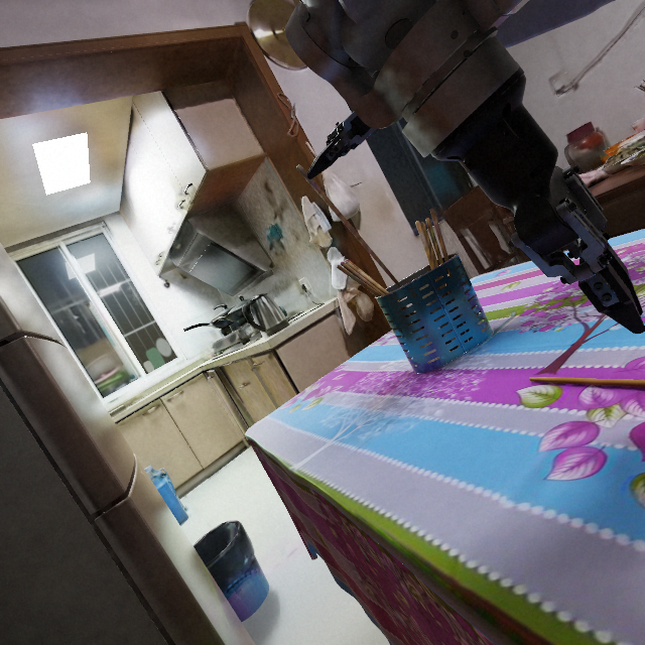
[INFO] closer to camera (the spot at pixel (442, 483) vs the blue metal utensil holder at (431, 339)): spot at pixel (442, 483)
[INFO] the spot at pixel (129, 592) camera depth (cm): 71.1
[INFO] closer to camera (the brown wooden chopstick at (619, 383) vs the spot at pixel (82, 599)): brown wooden chopstick at (619, 383)
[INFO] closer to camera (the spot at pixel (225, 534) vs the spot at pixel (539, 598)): spot at pixel (539, 598)
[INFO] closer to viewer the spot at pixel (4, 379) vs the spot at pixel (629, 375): spot at pixel (629, 375)
